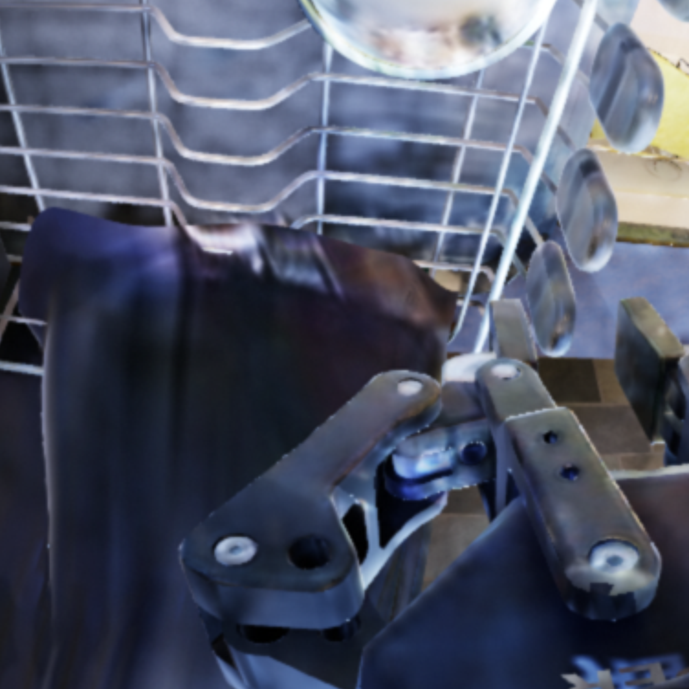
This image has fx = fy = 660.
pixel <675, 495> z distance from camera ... 8.6 cm.
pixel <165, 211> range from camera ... 37.4 cm.
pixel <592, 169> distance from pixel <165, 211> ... 24.1 cm.
